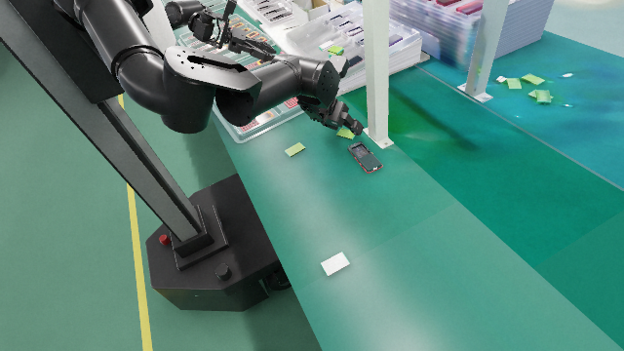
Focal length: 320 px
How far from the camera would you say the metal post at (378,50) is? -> about 0.751 m
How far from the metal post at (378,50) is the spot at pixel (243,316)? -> about 1.263 m
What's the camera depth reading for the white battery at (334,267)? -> about 0.705 m
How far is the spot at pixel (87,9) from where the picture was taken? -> about 0.524 m
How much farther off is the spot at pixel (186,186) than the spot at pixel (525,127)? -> about 1.200 m
